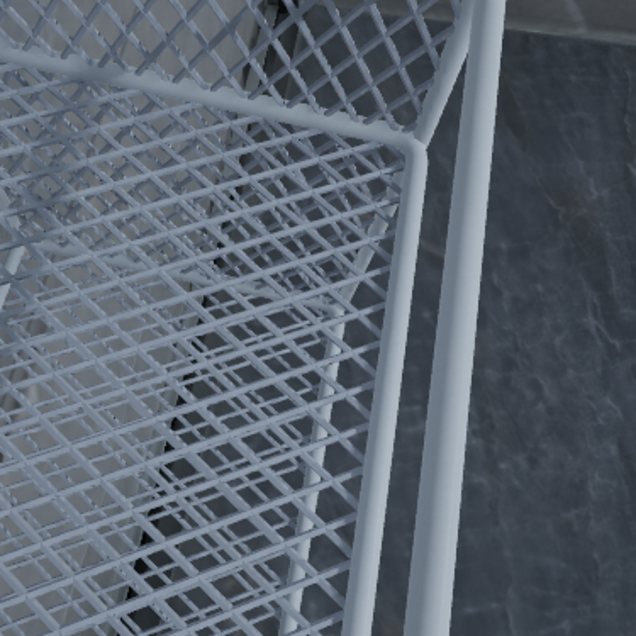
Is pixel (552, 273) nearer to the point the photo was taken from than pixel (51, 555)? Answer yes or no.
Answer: No
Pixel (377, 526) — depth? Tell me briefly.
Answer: Somewhere near 12 centimetres.
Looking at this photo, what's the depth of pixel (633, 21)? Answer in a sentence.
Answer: The camera is 68 centimetres from pixel (633, 21).
